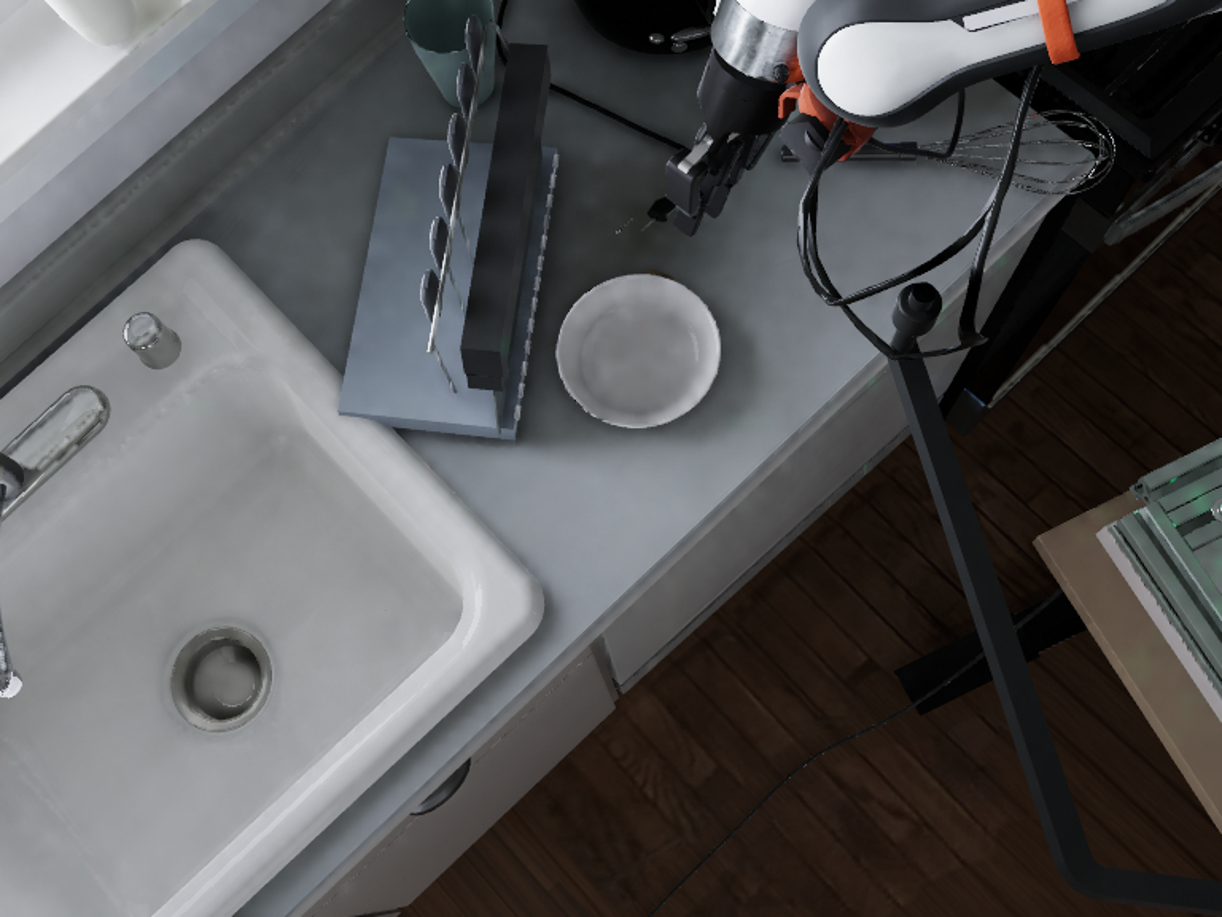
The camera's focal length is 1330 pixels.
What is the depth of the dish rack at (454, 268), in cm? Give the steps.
True size: about 17.8 cm
Opposite edges: (375, 209), (545, 242)
Size in the image = sqrt((545 - 375)^2 + (242 - 209)^2) = 173 px
Depth = focal length * true size / size in the image = 1330 * 17.8 / 173 = 136.8 cm
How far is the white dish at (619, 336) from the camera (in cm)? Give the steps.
True size: about 15.4 cm
Opposite edges: (557, 351), (720, 351)
Size in the image = 720 - 557 = 163 px
Depth = focal length * true size / size in the image = 1330 * 15.4 / 163 = 125.7 cm
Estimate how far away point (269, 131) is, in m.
1.42
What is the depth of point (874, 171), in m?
1.31
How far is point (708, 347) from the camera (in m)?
1.27
